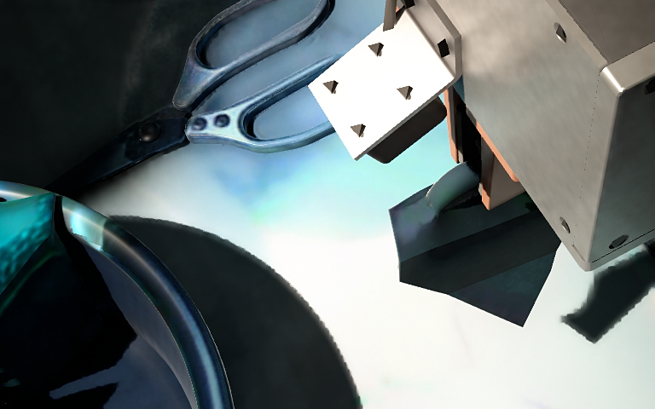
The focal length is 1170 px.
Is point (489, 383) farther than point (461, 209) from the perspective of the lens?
Yes

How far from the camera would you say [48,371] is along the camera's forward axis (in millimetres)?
522

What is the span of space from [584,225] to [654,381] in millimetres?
252

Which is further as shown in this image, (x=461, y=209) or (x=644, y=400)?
(x=644, y=400)

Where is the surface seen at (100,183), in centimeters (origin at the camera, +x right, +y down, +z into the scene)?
(-11.3, -1.0, 57.9)

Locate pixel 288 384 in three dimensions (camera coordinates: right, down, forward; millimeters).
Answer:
(-17, 80, 517)

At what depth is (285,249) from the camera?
21.57 inches

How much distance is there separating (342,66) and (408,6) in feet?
0.087

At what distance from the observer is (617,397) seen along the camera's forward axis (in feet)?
1.621

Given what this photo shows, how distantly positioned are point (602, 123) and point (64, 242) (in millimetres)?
309

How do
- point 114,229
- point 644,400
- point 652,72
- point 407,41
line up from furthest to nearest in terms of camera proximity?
point 644,400, point 114,229, point 407,41, point 652,72

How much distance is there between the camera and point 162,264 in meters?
0.455

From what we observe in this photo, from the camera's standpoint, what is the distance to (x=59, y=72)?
24.15 inches

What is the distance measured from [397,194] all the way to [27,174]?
188 mm

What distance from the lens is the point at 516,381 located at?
0.503 metres

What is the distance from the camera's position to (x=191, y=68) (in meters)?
0.593

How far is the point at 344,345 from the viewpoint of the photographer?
522mm
